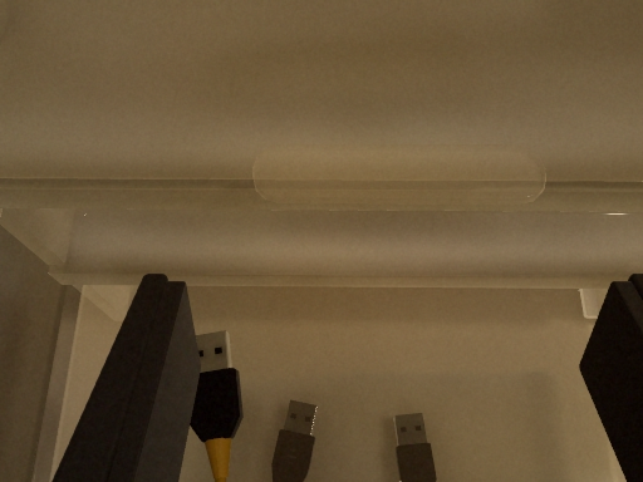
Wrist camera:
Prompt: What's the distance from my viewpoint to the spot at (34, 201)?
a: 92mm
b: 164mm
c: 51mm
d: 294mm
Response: b

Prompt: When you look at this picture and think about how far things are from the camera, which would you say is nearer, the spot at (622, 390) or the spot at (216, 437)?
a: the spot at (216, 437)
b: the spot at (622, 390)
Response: b

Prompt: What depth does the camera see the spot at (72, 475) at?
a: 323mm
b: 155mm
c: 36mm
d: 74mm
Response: d

